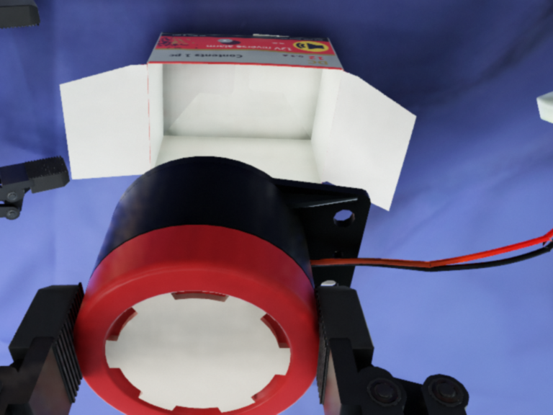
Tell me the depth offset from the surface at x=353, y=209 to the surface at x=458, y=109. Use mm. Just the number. 141
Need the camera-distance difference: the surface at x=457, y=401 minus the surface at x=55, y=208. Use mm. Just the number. -210
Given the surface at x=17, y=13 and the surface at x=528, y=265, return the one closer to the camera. surface at x=17, y=13
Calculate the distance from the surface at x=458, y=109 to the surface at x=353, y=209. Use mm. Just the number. 168
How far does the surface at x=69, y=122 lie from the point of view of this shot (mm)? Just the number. 207
